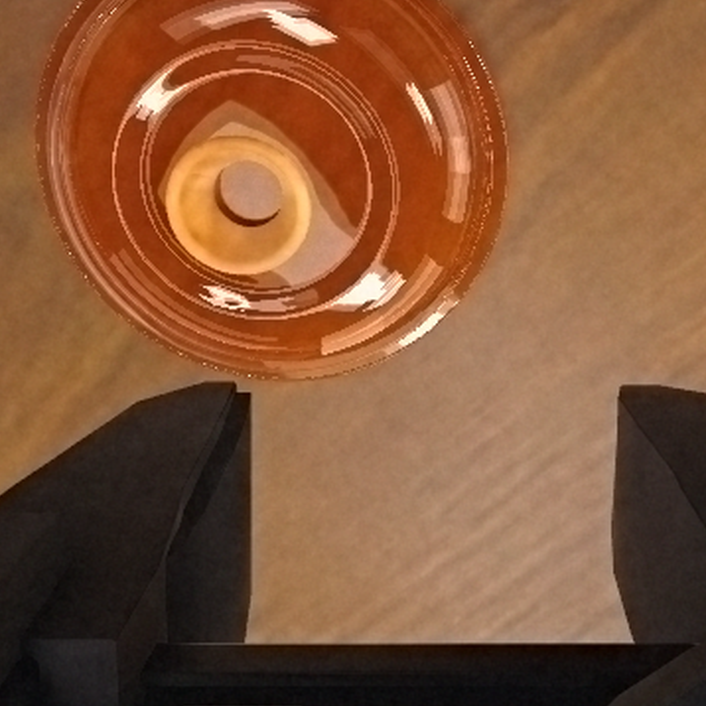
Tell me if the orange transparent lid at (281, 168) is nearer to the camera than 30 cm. yes
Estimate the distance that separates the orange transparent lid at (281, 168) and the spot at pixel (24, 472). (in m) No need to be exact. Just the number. 0.11
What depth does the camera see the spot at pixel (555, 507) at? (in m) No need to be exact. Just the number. 0.19
